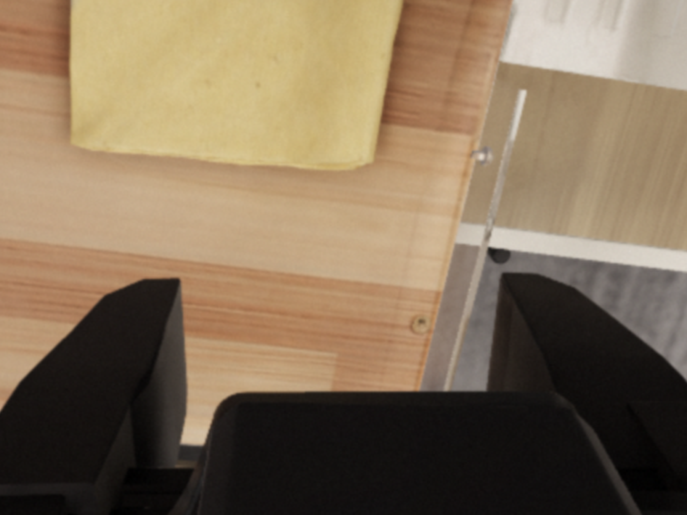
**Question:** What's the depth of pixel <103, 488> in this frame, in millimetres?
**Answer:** Around 78 mm.

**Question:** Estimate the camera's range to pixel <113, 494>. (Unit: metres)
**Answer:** Pixel <113, 494> sits about 0.08 m away.

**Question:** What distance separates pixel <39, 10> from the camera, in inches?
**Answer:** It's roughly 9 in from the lens.

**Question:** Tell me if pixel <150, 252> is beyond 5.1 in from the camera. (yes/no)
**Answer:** yes

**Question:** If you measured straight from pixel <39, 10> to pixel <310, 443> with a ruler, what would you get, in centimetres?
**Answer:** Best guess: 22 cm.

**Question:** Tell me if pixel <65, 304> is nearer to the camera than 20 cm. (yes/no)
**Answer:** no

